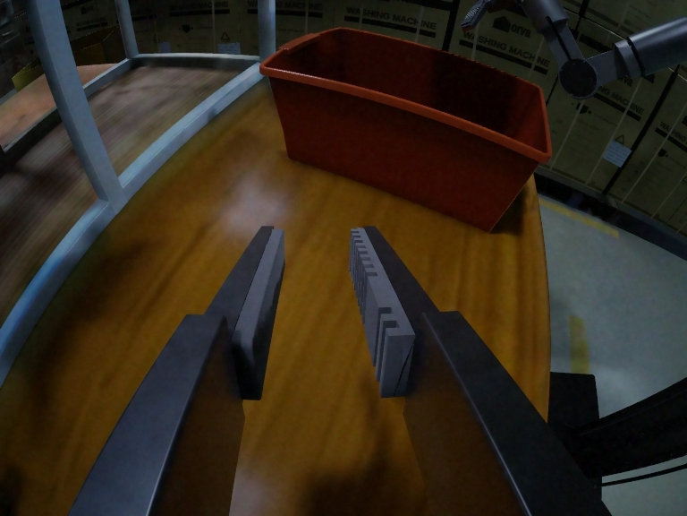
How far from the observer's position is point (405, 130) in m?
0.323

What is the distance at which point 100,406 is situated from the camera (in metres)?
0.227

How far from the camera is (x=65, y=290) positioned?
29.0 centimetres

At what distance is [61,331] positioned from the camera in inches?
10.30

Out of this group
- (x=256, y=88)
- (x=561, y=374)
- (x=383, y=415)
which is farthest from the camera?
(x=561, y=374)

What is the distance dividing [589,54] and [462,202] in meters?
1.632

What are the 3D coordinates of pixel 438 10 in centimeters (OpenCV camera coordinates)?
(46.1, -119.7, 129.1)

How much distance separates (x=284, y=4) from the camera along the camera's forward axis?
4.805ft

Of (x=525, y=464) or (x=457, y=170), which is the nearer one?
(x=525, y=464)

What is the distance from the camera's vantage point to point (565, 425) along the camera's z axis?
2.298 ft

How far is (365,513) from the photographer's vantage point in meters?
0.204

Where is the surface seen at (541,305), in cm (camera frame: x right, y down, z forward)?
(21.9, 5.2, 32.8)

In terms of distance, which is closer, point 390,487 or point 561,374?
point 390,487

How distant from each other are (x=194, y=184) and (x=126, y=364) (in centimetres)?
24.1

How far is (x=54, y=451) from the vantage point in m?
0.190

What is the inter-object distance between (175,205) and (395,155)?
267 millimetres

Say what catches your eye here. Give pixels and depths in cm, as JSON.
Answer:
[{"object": "red plastic bin", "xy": [477, 135], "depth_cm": 29.0}]

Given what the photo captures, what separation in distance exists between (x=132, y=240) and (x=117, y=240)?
0.023 meters
